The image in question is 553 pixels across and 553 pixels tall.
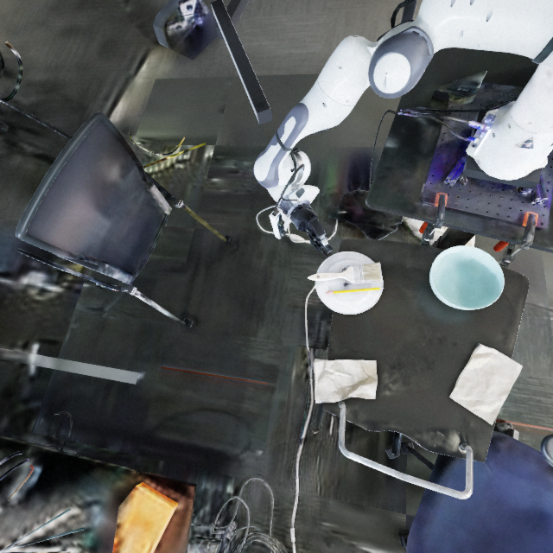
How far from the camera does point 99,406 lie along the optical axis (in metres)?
1.601

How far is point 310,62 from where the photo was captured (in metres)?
2.173

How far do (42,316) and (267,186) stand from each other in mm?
1694

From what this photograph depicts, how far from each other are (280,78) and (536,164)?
188.2 cm

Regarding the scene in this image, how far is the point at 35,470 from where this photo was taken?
0.998 meters

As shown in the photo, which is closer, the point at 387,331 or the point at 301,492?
the point at 387,331

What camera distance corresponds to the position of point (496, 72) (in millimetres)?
976

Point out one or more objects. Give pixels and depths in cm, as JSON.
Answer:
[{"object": "white plate", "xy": [340, 304], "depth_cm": 87.5}, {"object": "black chair", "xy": [117, 234], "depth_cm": 118.1}, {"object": "crumpled paper towel", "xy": [491, 367], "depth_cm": 77.2}, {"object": "teal bowl", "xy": [474, 271], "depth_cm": 84.8}, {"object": "paint brush", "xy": [354, 275], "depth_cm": 87.7}]

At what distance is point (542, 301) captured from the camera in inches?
57.19

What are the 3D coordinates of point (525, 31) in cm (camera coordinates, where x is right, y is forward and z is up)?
(41.4, 51.9, 40.6)

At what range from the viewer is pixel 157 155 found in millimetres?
2102

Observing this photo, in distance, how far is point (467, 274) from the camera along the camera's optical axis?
85.5cm

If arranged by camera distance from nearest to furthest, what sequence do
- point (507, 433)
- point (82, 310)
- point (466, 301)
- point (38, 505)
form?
point (466, 301) → point (38, 505) → point (507, 433) → point (82, 310)

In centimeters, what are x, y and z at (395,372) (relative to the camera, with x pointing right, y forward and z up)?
(30.6, 80.4, -24.8)

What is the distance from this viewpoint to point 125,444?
1521mm

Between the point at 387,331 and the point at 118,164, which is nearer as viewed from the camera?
the point at 387,331

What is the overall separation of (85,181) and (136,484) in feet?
3.065

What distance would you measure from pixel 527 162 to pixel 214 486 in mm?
1638
